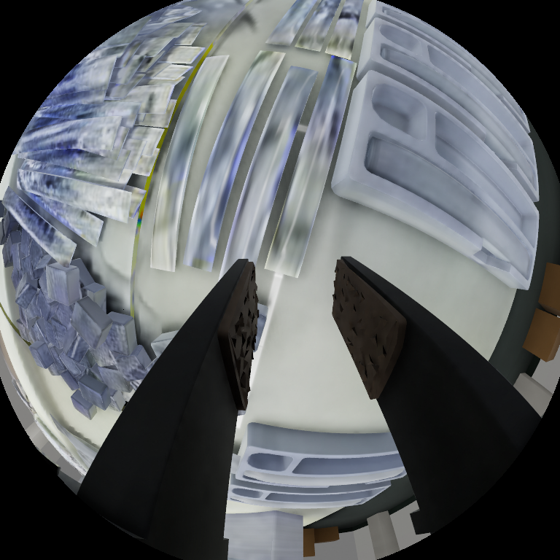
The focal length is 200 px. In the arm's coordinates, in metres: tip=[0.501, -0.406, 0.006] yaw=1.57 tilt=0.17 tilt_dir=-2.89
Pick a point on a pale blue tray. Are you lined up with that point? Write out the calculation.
Pale blue tray: at (409, 124)
Spot straight below the gripper: (292, 271)
Gap right in the image: about 0.089 m
Gap up in the image: about 0.108 m
Image right, in the arm's axes = (cos(yaw), sin(yaw)) = (cos(1.57), sin(1.57)) = (0.001, 1.000)
Image up, in the arm's axes = (-sin(yaw), cos(yaw)) = (-1.000, 0.001)
Move = gap right * image right + gap up * image up = 0.089 * (0.001, 1.000) + 0.108 * (-1.000, 0.001) = (-0.108, 0.089) m
New position = tip + move = (0.501, -0.406) + (-0.108, 0.089) = (0.393, -0.317) m
Distance to move = sqrt((-0.108)^2 + 0.089^2) = 0.140 m
Lined up (within 0.02 m)? 0.140 >= 0.02, so no
